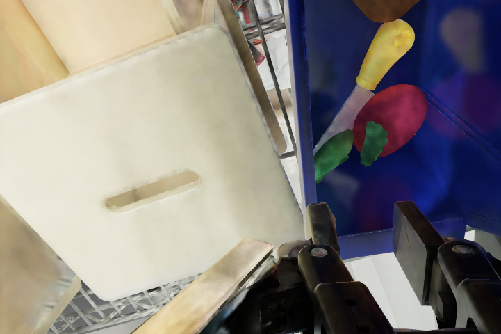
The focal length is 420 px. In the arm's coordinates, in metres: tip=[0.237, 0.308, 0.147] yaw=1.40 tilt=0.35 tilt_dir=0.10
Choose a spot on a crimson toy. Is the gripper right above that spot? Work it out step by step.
Crimson toy: pixel (386, 120)
Spot straight below the gripper: (300, 75)
Error right in the image ≈ 0.062 m
Error up in the image ≈ -0.036 m
Image right, in the arm's axes = (cos(yaw), sin(yaw)) = (cos(1.40), sin(1.40)) = (0.170, 0.985)
Image up, in the arm's axes = (-sin(yaw), cos(yaw)) = (-0.985, 0.170)
Move = error right × image right + error up × image up = 0.062 × (0.170, 0.985) + (-0.036) × (-0.985, 0.170) = (0.046, 0.055) m
New position = tip + move = (0.237, 0.308) + (0.046, 0.055) = (0.283, 0.363) m
Length of the move = √(0.046² + 0.055²) = 0.072 m
Lined up (within 0.02 m)? 0.072 ≥ 0.02, so no
